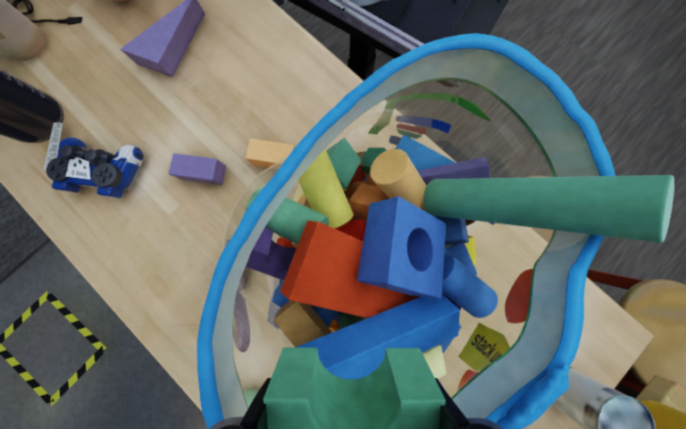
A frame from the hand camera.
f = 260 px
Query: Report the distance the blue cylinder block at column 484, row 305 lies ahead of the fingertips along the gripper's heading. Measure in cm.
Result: 11.7
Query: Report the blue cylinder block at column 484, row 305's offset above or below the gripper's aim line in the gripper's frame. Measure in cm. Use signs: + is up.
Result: 1.7
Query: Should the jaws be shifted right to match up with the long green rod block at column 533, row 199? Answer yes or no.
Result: yes
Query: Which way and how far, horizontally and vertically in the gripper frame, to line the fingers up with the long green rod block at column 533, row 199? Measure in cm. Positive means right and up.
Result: (13.3, 10.7)
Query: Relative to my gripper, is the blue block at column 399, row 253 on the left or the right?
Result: right
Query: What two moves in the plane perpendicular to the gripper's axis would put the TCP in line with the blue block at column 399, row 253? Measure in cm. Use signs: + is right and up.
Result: (4.2, 6.8)
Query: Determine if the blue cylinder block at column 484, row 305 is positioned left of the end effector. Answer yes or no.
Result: no
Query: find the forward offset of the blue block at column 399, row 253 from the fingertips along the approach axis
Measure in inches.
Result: 2.7
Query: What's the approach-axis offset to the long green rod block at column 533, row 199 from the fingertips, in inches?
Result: 1.6
